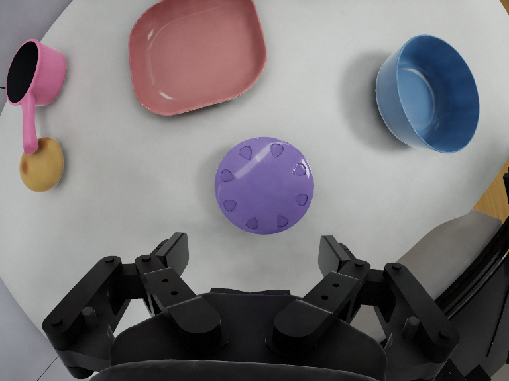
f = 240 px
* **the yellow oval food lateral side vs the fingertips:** left
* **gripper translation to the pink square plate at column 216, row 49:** 3.9 centimetres to the left / 16.3 centimetres up / 8.2 centimetres forward
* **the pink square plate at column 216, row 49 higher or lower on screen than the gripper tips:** higher
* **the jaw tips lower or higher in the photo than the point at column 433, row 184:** lower
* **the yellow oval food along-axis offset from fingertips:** 5.2 centimetres
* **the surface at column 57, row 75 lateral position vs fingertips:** 24.5 centimetres to the left
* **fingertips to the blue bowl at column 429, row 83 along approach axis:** 7.7 centimetres
